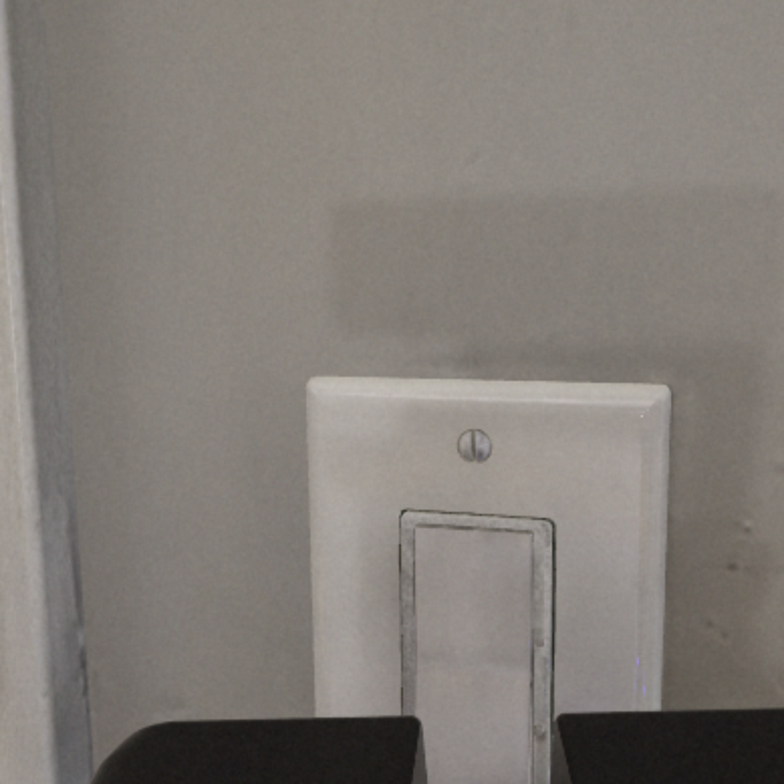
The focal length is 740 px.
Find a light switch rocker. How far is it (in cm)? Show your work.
Pixel: (462, 716)
Endpoints: (415, 665), (532, 665)
Apparent size = 532 - 415 = 117 px
Actual size ≈ 2.6 cm
Distance from the camera = focal length · actual size / apparent size = 740 · 2.6 / 117 = 16.4 cm
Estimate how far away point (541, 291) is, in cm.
15.7
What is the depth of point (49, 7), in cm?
17.6
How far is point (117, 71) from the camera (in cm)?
17.4
